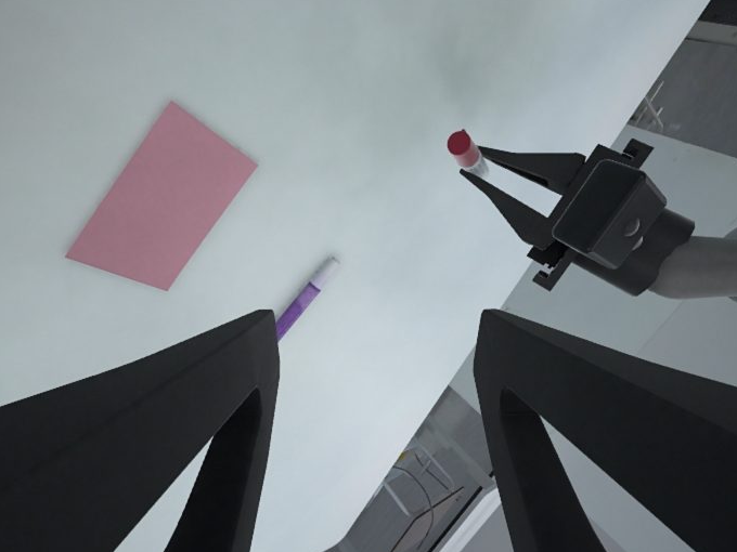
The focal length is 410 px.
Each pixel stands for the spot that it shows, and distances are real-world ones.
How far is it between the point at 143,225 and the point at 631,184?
0.291 metres

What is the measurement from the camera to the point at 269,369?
69 mm

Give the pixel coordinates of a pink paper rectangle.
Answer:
(144, 248)

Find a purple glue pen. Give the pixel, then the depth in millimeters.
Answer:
(281, 330), 416 millimeters

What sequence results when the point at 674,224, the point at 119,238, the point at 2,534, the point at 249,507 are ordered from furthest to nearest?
the point at 119,238, the point at 674,224, the point at 249,507, the point at 2,534

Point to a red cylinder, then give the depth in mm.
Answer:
(460, 147), 241 mm

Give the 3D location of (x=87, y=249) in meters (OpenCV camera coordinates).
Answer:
(-0.187, -0.017, 0.269)

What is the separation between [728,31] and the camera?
3.836 feet

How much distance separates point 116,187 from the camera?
0.261 m

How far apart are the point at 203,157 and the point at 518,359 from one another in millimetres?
283

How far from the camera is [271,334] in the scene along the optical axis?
0.233 ft

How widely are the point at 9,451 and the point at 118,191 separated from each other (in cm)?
28.6

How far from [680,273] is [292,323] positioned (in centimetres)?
31.8

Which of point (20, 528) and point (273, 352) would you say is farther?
point (273, 352)

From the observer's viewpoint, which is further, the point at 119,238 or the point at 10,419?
the point at 119,238

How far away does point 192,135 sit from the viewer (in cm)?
27.4

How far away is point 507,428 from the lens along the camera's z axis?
0.205ft

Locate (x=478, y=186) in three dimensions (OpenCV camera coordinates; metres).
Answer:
(0.079, -0.064, 0.301)

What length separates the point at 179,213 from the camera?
29.6cm

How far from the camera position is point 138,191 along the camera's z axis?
0.271 meters
